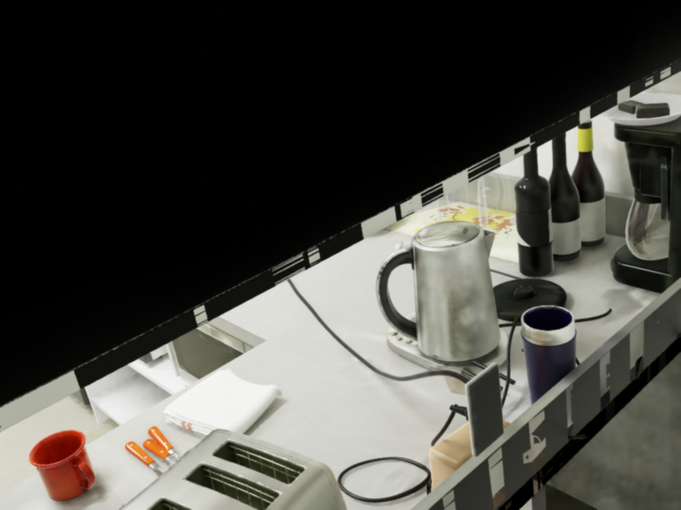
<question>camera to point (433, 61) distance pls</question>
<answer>0.78 m</answer>
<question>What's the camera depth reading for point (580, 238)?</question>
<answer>1.75 m</answer>
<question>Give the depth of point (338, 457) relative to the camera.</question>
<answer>1.23 m</answer>
